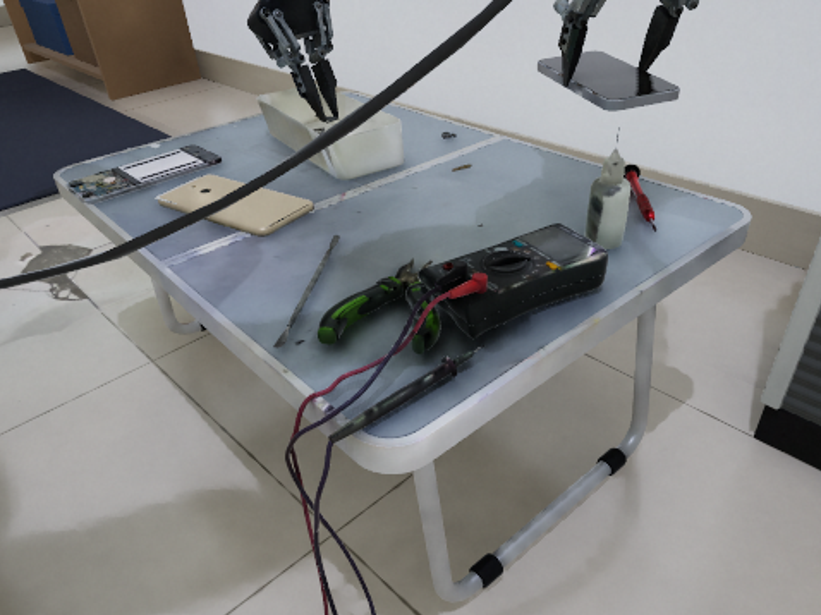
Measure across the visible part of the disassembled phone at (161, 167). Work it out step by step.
Physical size ≈ 15.4 cm
Edge pixels: (75, 194), (213, 152)
Size in pixels = √((213 − 75)² + (194 − 152)²) = 144 px
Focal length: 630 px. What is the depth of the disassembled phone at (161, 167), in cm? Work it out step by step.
Distance = focal length × physical size ÷ size in pixels = 630 × 15.4 ÷ 144 = 67.4 cm
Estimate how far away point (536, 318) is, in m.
0.44
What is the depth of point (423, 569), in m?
0.58
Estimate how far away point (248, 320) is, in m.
0.46
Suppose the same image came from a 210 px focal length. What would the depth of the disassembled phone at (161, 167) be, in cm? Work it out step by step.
Distance = focal length × physical size ÷ size in pixels = 210 × 15.4 ÷ 144 = 22.5 cm
